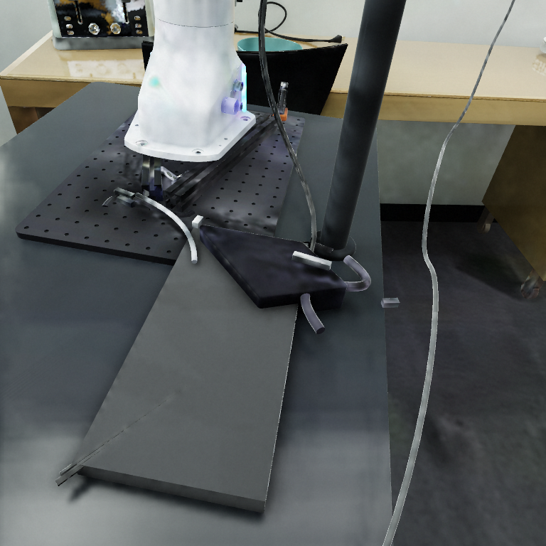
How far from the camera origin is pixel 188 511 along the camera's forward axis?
318 millimetres

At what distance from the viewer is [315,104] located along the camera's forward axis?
1.095 metres

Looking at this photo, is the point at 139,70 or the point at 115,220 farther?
the point at 139,70

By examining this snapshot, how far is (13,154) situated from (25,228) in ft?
0.689

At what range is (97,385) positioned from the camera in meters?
0.387

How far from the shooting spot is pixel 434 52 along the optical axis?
56.75 inches

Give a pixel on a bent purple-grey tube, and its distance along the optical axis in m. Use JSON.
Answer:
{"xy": [358, 271], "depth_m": 0.481}

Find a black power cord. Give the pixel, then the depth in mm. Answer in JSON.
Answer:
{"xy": [334, 40], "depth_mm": 1425}

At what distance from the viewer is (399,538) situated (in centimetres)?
107.6

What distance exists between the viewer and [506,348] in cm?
155.9

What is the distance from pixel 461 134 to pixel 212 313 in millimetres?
1764

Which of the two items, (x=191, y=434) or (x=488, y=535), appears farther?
(x=488, y=535)

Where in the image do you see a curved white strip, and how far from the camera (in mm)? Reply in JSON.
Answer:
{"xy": [175, 217], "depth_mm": 540}

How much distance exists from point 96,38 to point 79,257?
99.6 centimetres

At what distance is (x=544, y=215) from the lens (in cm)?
162.7

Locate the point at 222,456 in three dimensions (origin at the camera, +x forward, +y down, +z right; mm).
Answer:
(329, 139, -38)

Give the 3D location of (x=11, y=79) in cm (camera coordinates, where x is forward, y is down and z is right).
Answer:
(104.5, -46.4, -62.9)

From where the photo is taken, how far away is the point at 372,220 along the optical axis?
24.09 inches

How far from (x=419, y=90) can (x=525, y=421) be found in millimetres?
1037

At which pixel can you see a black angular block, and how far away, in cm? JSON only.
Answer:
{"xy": [244, 254], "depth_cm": 48.1}

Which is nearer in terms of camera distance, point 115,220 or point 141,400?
point 141,400
